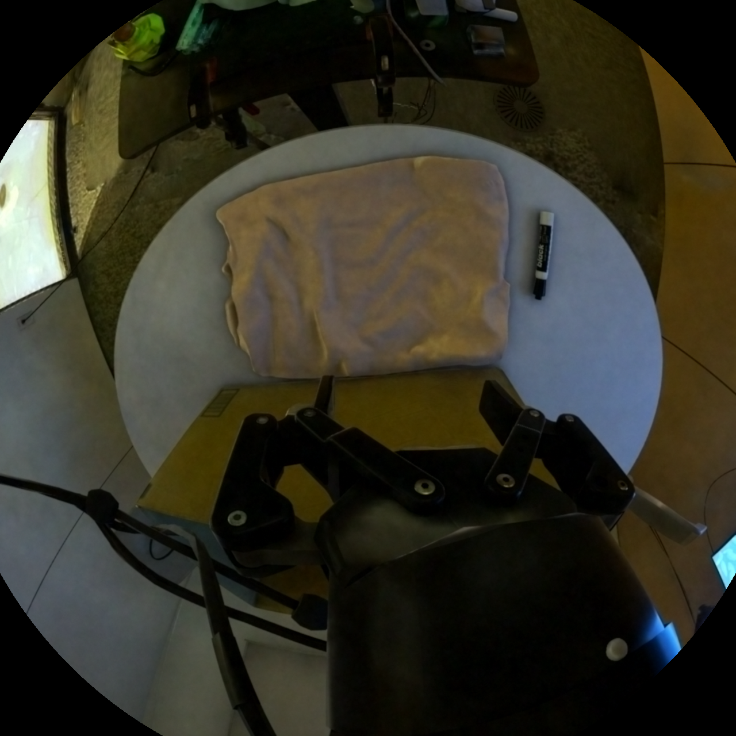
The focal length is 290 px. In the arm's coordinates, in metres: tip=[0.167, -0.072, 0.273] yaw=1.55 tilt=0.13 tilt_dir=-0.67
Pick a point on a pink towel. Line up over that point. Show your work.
Pink towel: pixel (299, 278)
Going straight down, the gripper lands at: (396, 291)
Offset right in the picture ≈ -0.128 m
Offset up in the picture ≈ 0.010 m
Picture right, in the arm's axes = (cos(yaw), sin(yaw)) = (cos(1.55), sin(1.55)) = (0.021, 1.000)
Picture up, in the arm's axes = (-sin(yaw), cos(yaw)) = (-1.000, 0.021)
Move = offset right × picture right + offset up × picture up = -0.128 × (0.021, 1.000) + 0.010 × (-1.000, 0.021) = (-0.013, -0.128) m
Target = tip + move = (0.167, -0.072) + (-0.013, -0.128) = (0.154, -0.200) m
Length of the move = √((-0.013)² + (-0.128)²) = 0.129 m
Lined up before the move (within 0.02 m)? 0.129 ≥ 0.02, so no
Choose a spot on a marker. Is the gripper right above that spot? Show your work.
Marker: pixel (544, 232)
Going straight down, the gripper lands at: (396, 291)
Offset right in the picture ≈ 0.186 m
Offset up in the picture ≈ 0.108 m
Picture right, in the arm's axes = (cos(yaw), sin(yaw)) = (cos(1.55), sin(1.55)) = (0.021, 1.000)
Picture up, in the arm's axes = (-sin(yaw), cos(yaw)) = (-1.000, 0.021)
Move = offset right × picture right + offset up × picture up = 0.186 × (0.021, 1.000) + 0.108 × (-1.000, 0.021) = (-0.104, 0.188) m
Target = tip + move = (0.167, -0.072) + (-0.104, 0.188) = (0.063, 0.116) m
Length of the move = √((-0.104)² + 0.188²) = 0.215 m
Lined up (within 0.02 m)? 0.215 ≥ 0.02, so no
